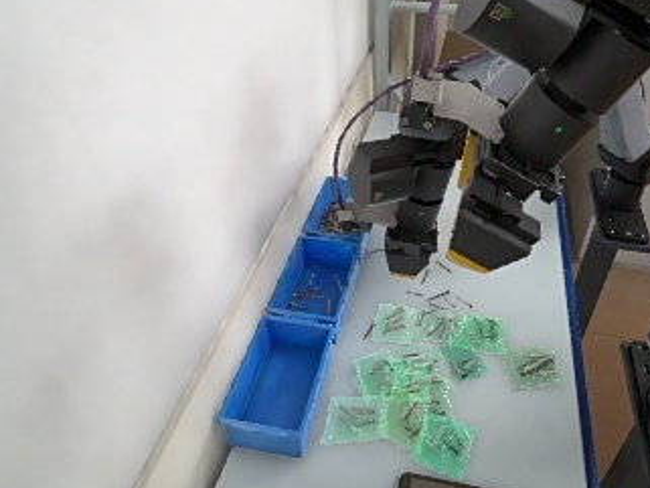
the blue bin at (296, 363) depth estimate (cm): 72
depth of the spot at (37, 223) (cm): 33
nearest to cam (the filled green bag at (545, 373)|the spot at (618, 177)): filled green bag at (545, 373)
distance from camera to the spot at (588, 201) (cm): 183
line length the filled green bag at (545, 373) to the blue bin at (296, 363) (cm): 32
the spot at (584, 414) depth (cm): 64
the spot at (618, 246) z distance from camera (cm): 84
3D distance between the spot at (9, 118) and the spot at (584, 414) (cm): 65
